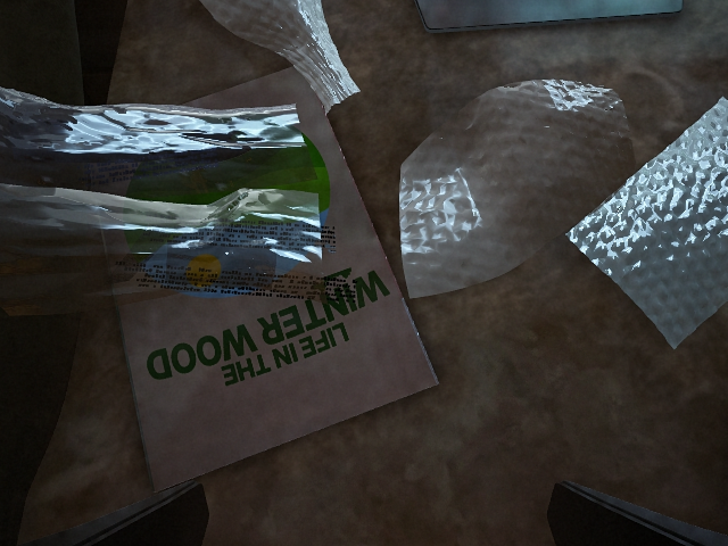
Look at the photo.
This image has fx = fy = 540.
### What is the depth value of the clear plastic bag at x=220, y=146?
Close to 27.7 cm.

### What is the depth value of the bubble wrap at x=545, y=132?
Close to 27.3 cm.

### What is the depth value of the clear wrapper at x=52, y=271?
Close to 24.2 cm.

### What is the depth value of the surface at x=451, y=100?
Close to 34.4 cm.

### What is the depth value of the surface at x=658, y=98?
Close to 33.3 cm.

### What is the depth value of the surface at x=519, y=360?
Close to 28.2 cm.

